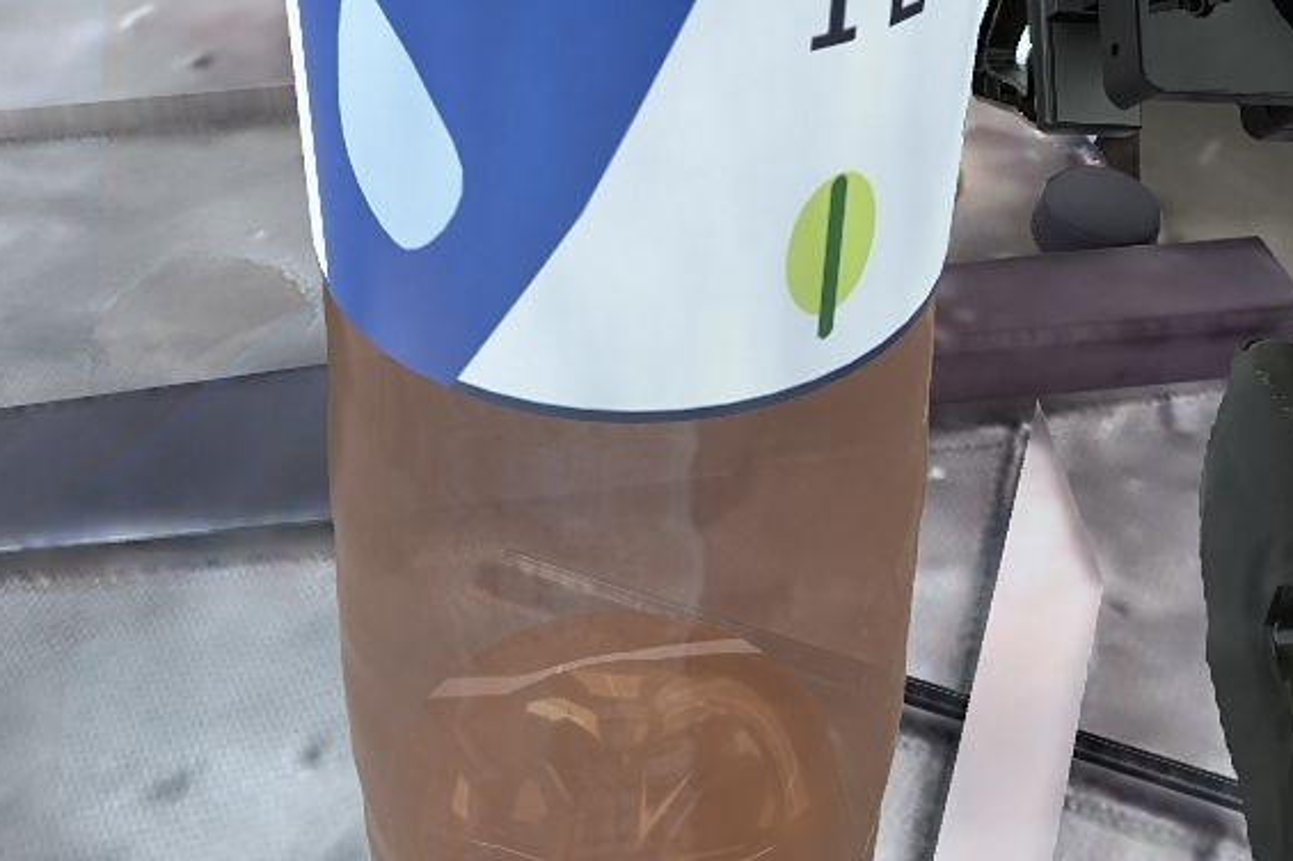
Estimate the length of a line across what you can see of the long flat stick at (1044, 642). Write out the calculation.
True size ~ 1.9 cm
Edge pixels: (986, 629), (1091, 653)
Size in pixels = sqrt((1091 - 986)**2 + (653 - 629)**2) = 108 px
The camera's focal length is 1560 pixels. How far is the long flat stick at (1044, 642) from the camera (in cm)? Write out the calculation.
Distance = focal length * true size / size in pixels = 1560 * 1.9 / 108 = 27.4 cm
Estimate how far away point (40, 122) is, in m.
0.408
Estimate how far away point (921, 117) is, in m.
0.142
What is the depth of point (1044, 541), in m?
0.311
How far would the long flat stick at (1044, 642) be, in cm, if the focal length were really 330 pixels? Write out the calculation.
Distance = focal length * true size / size in pixels = 330 * 1.9 / 108 = 5.8 cm
